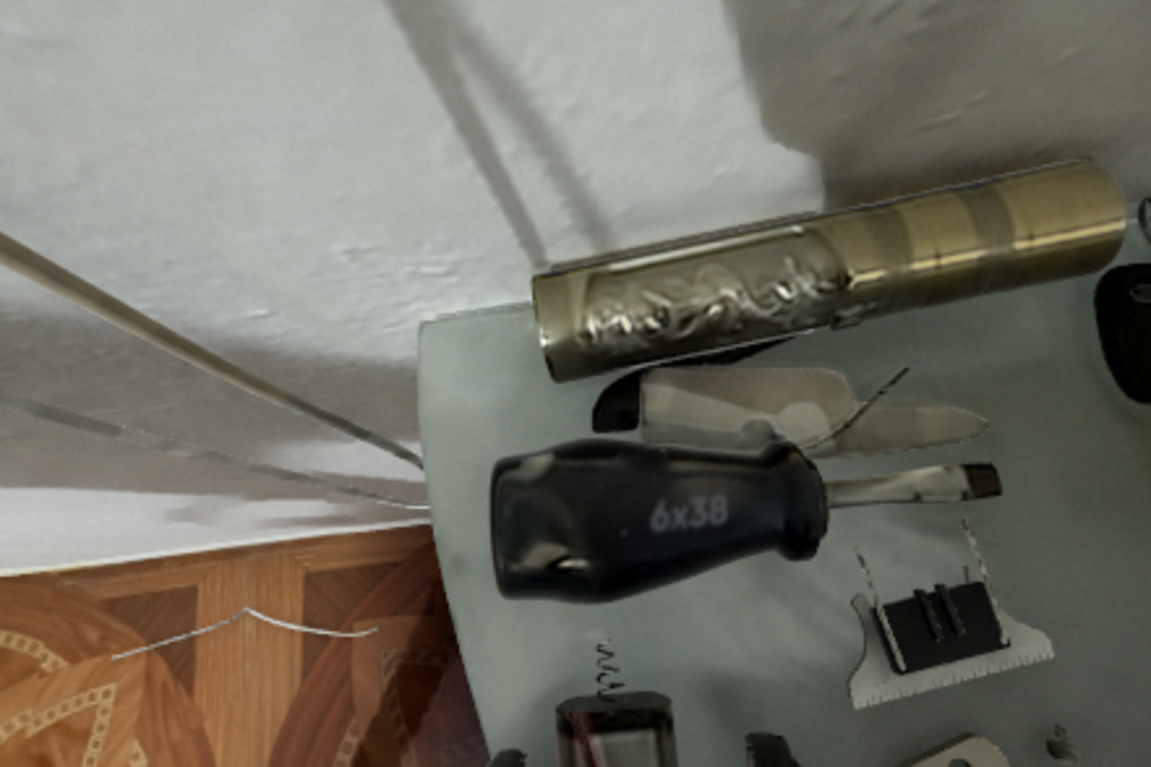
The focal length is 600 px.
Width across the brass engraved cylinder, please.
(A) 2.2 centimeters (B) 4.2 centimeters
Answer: A
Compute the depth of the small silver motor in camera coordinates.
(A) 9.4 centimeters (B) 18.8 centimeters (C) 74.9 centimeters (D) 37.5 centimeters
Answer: A
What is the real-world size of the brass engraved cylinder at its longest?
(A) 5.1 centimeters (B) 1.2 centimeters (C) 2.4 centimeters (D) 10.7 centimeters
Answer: D
